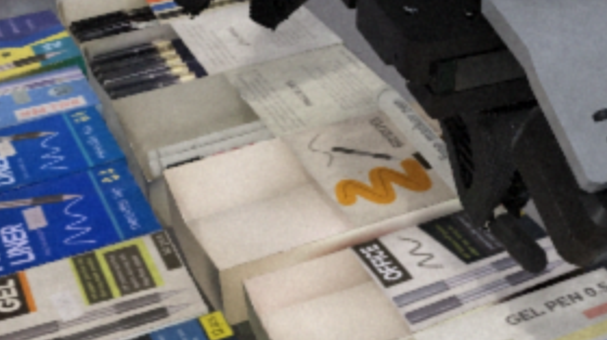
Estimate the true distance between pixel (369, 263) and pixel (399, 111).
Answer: 0.085 meters.
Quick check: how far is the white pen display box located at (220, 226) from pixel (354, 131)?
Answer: 0.090 meters.
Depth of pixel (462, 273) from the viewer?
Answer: 0.468 meters.
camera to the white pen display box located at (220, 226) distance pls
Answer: 0.564 meters.
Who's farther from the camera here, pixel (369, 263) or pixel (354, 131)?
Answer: Pixel (354, 131).
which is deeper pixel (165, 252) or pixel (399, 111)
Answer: Pixel (165, 252).
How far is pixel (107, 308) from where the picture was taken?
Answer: 0.470 meters.
